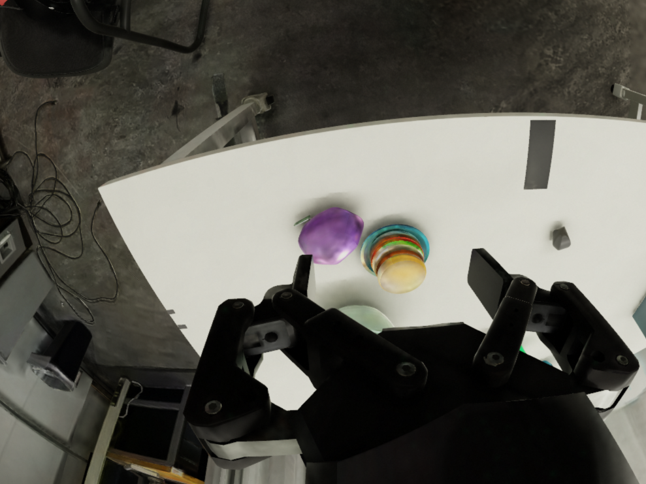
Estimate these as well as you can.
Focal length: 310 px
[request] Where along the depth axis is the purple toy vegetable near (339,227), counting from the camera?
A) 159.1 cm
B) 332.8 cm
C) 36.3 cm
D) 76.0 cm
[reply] C)
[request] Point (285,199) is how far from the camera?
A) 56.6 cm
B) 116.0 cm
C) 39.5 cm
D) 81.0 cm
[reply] C)
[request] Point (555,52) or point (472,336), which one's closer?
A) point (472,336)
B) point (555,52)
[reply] A)
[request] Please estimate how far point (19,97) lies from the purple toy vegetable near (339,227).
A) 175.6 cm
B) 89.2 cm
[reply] A)
